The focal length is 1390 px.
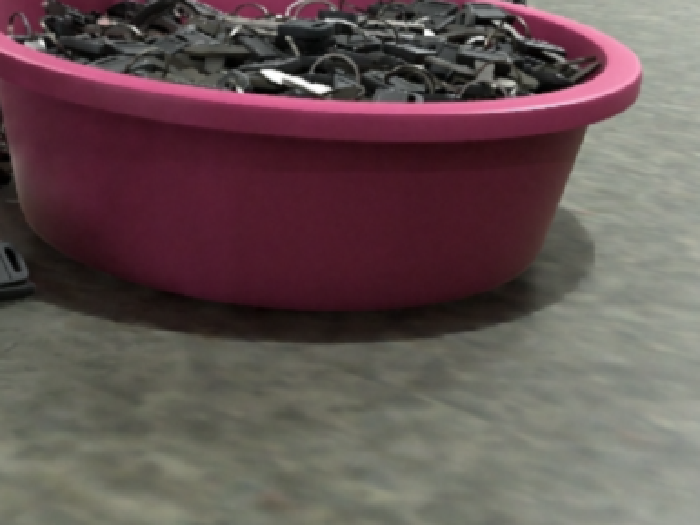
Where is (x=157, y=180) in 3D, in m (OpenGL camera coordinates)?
(-0.080, 0.034, -0.572)

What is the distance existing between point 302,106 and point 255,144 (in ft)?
0.104

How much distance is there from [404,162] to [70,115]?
14.2 cm

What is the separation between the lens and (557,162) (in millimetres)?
629

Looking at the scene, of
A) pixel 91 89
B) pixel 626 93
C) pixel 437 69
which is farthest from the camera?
pixel 437 69

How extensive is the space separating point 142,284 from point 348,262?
0.301ft

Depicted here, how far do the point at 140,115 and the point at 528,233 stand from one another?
196 mm

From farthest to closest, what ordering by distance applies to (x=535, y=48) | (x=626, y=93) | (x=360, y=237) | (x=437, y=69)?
(x=535, y=48) > (x=437, y=69) > (x=626, y=93) > (x=360, y=237)

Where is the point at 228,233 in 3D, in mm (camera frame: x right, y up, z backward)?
(-50, 12, -576)

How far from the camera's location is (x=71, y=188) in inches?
23.67

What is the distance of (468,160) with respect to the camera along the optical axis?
58.0 cm

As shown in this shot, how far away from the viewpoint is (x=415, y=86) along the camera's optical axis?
24.19 inches

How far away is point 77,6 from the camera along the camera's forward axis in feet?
2.490

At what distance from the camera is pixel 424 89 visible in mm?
612

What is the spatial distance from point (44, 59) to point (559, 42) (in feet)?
0.969

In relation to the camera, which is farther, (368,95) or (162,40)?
(162,40)

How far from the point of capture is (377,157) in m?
0.561

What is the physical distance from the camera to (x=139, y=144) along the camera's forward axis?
567 millimetres

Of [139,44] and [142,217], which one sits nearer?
[142,217]

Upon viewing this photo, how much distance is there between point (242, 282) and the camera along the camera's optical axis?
587 mm

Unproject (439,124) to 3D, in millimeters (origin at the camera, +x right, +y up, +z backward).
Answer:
(34, 53, -543)

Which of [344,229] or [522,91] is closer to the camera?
[344,229]

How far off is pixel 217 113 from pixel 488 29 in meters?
0.262
